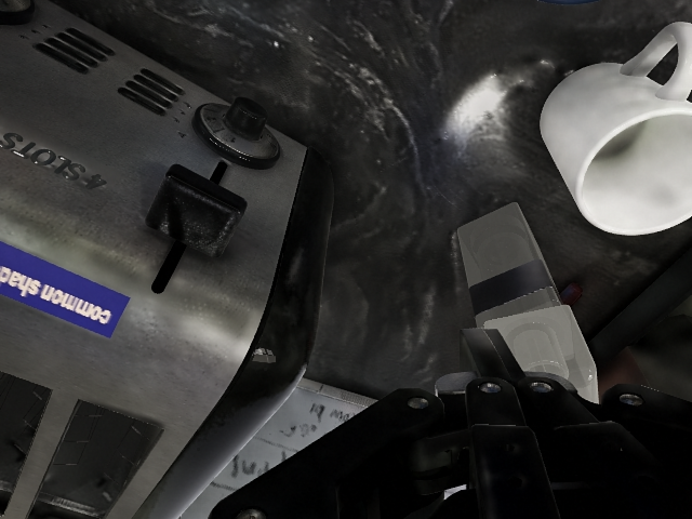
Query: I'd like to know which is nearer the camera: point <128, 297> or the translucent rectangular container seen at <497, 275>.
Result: point <128, 297>
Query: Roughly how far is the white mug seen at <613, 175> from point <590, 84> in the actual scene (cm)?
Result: 6.2
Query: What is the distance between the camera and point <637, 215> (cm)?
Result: 27.4
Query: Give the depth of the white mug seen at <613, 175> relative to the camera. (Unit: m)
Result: 0.306
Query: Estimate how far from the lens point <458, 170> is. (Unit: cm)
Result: 33.9
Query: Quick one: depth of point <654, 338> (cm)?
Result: 38.0
